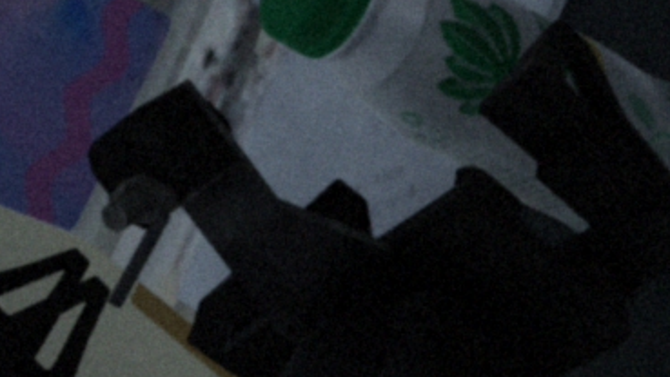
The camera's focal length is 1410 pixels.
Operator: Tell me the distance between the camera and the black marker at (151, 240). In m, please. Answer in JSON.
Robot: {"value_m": 0.855}
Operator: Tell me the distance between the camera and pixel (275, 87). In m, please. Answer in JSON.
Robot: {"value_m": 0.805}
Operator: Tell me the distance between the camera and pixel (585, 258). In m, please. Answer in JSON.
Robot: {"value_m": 0.385}
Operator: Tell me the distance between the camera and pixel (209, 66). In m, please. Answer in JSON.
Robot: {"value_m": 0.864}
